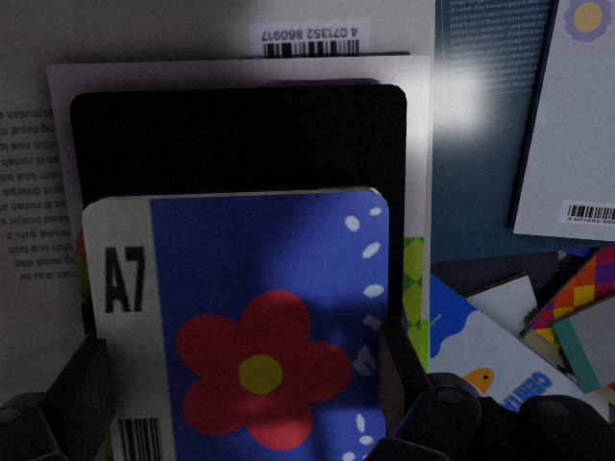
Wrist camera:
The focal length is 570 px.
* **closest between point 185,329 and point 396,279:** Point 185,329
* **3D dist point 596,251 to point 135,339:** 14.7 inches
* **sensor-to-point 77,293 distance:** 7.9 inches
